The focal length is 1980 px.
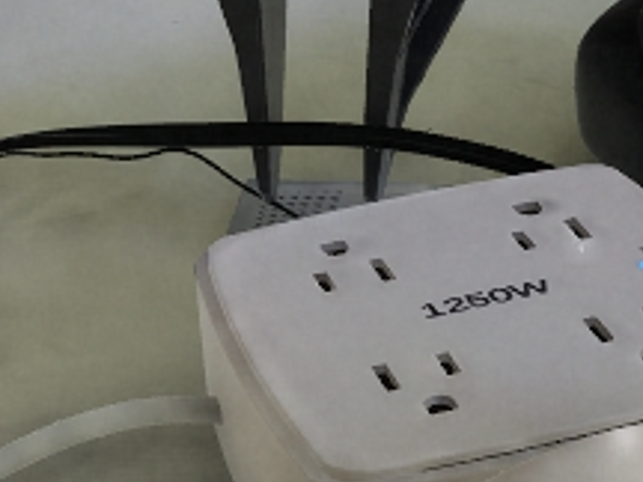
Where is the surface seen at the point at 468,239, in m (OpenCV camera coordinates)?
(0.032, 0.000, 0.423)

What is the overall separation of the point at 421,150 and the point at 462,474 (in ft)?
0.445

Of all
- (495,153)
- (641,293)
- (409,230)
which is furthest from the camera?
(495,153)

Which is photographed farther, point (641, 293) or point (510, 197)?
point (510, 197)

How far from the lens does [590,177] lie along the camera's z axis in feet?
1.459

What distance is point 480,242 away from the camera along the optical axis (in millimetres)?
422

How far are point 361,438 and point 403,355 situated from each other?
0.029 m

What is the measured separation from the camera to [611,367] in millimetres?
378

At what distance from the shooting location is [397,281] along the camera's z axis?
0.410 meters

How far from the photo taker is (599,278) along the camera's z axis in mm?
407

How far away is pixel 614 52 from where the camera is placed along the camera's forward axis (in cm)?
50.5

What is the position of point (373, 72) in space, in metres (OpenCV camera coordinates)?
(0.013, -0.040, 0.476)

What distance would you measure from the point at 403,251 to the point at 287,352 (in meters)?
0.044

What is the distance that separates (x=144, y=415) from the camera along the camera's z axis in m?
0.414

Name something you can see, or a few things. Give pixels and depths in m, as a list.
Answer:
- black power cord [376, 135]: 0.478 m

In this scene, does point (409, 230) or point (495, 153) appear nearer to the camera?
point (409, 230)

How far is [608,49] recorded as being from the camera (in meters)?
0.508

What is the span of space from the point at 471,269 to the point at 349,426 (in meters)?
0.061
